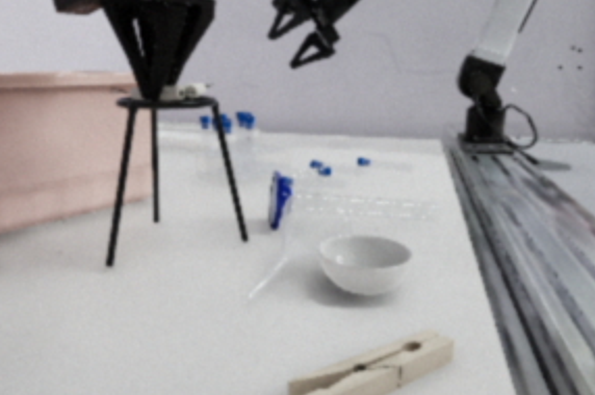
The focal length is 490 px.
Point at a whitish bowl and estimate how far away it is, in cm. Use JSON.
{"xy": [375, 254], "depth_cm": 36.7}
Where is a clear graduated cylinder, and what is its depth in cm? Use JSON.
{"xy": [363, 206], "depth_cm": 47.0}
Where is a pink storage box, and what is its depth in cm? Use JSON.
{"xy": [32, 127], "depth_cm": 44.4}
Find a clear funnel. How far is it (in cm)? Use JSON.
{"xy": [302, 231], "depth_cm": 36.1}
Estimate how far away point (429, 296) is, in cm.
33.2
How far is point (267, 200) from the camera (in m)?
0.566
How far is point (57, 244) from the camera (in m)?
0.429
